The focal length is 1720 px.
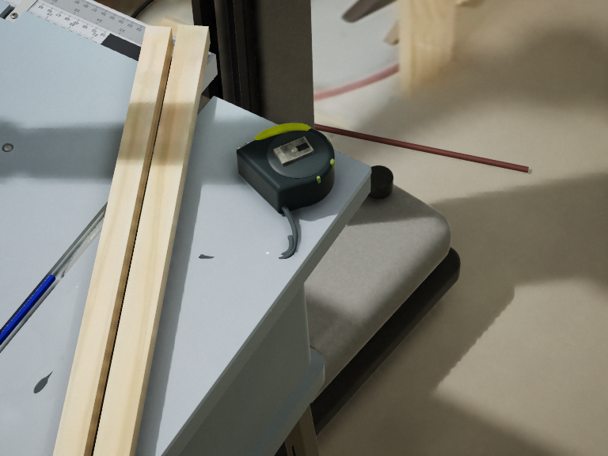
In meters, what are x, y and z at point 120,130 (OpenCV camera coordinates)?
(-0.162, -0.087, 1.522)

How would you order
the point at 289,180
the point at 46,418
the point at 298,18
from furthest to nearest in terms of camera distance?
the point at 298,18, the point at 289,180, the point at 46,418

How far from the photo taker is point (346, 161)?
4.905 feet

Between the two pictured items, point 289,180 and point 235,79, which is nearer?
point 289,180

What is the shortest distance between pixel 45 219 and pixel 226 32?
626 millimetres

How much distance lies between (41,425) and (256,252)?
0.233 meters

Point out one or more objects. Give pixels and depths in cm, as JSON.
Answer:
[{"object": "wooden strip", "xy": [180, 87], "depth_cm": 152.2}]

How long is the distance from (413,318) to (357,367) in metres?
0.118

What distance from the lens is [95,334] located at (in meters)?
1.364

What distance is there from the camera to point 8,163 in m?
1.502

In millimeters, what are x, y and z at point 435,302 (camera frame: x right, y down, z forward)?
(182, 104, 2392)

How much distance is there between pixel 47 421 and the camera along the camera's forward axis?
4.416 ft

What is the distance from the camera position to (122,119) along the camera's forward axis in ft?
5.019

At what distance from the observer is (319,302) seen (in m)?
2.245

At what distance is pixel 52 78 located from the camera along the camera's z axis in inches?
61.44

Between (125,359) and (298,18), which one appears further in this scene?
(298,18)

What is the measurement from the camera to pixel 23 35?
1.594 meters

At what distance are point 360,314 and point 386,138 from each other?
18.62 inches
